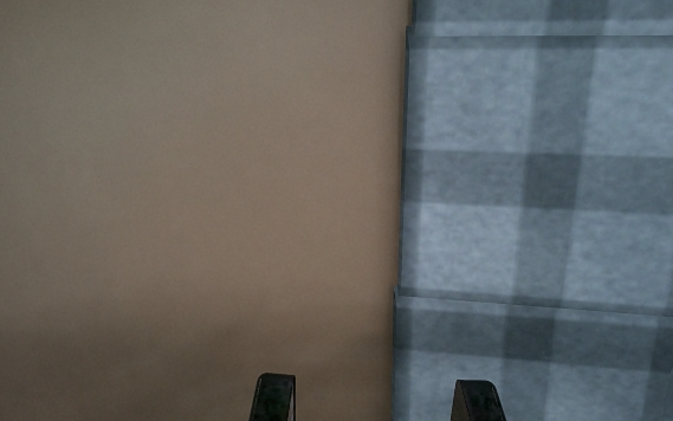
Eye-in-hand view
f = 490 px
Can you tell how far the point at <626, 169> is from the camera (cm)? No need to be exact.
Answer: roughly 12 cm
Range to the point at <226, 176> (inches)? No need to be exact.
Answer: roughly 6 in
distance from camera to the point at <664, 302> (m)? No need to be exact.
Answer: roughly 0.13 m
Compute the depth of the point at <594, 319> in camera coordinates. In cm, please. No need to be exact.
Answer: roughly 14 cm
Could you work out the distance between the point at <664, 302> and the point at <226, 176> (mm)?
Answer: roughly 127 mm
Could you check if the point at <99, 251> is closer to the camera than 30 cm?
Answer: yes
